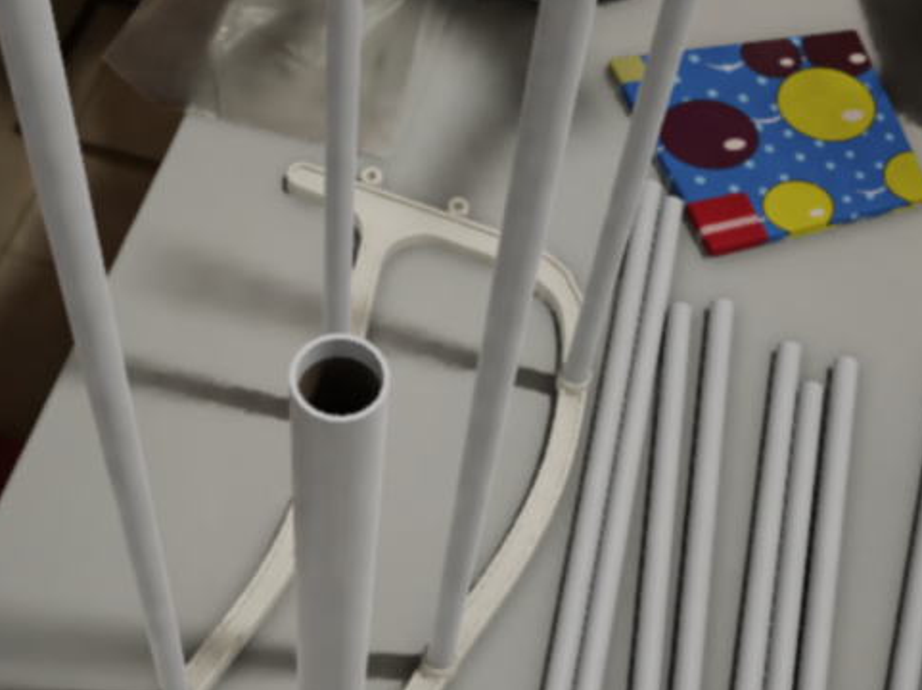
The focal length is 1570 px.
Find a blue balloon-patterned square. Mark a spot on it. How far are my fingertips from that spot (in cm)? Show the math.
Where the fingertips would meet: at (359, 546), depth ~ 11.3 cm
Blue balloon-patterned square: at (760, 152), depth ~ 80.0 cm
Ahead = object depth - fingertip depth = 80.0 - 11.3 = 68.7 cm
Right of the fingertips ~ 22.1 cm
Down from the fingertips ~ -8.0 cm
Straight-line distance = sqrt(ahead**2 + right**2 + down**2) = sqrt(68.7**2 + 22.1**2 + (-8.0)**2) = 72.6 cm
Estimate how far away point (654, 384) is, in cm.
73.7
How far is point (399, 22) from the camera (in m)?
0.849
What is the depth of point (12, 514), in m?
0.700
